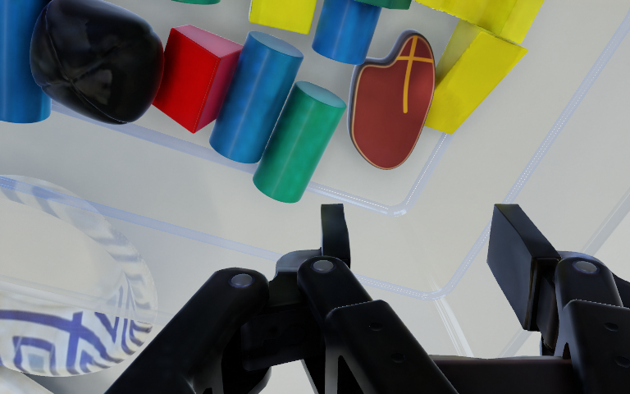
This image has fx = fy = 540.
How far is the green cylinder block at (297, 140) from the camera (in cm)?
28.6
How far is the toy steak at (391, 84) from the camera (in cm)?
28.7
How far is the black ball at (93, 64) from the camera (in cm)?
23.2
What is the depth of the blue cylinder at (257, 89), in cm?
26.6
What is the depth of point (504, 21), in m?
0.251
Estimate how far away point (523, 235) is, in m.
0.143
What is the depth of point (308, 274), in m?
0.120
